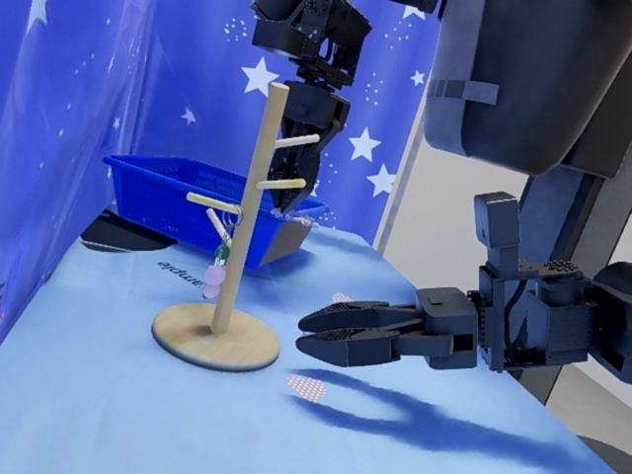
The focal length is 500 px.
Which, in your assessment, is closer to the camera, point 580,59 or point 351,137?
point 580,59

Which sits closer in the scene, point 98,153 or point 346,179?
point 98,153

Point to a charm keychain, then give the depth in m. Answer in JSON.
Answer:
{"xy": [213, 278], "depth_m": 0.519}

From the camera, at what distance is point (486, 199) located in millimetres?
457

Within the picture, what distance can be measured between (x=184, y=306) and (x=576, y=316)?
0.42 meters

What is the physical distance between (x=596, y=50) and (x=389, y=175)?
0.73 meters

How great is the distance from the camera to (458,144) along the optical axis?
690 mm

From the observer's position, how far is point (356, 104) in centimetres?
122.9

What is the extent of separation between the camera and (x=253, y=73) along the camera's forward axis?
1156 millimetres

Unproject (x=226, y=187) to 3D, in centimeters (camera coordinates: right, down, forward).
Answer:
(-18.4, -10.3, 102.6)

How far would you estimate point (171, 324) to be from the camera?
0.54 metres

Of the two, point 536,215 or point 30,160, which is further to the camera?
point 536,215

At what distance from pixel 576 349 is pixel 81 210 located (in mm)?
732

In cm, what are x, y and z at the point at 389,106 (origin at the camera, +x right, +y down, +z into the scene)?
(18.6, -33.1, 126.3)

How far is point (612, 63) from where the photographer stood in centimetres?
60.9

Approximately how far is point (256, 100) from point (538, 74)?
0.72 meters

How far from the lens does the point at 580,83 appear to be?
0.61 metres

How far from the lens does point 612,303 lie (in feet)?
1.52

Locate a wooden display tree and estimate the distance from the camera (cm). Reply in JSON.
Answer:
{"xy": [214, 337], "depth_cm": 53.7}
